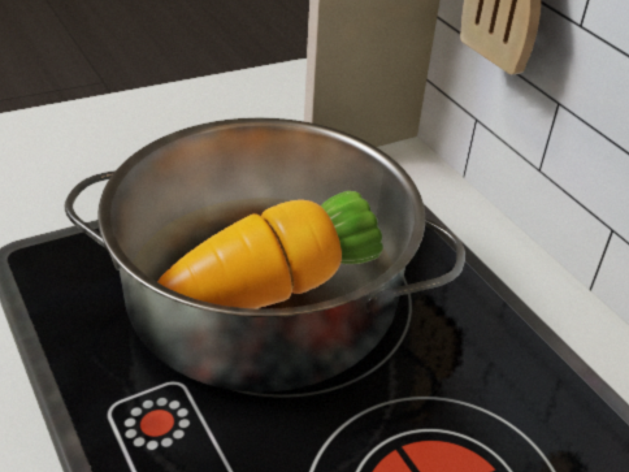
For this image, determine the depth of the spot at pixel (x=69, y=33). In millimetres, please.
It's about 1710 millimeters away.
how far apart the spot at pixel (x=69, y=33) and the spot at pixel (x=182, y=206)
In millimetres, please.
Roughly 1484 millimeters in a straight line.
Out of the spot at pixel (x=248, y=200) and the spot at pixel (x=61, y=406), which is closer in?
Going with the spot at pixel (x=61, y=406).
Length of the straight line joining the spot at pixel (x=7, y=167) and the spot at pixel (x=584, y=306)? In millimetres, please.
Looks like 284 millimeters.
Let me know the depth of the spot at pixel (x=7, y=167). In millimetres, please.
407 millimeters.
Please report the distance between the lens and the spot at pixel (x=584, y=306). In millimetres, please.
349 millimeters from the camera.
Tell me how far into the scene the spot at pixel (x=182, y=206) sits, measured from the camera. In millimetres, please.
It's 356 millimeters away.
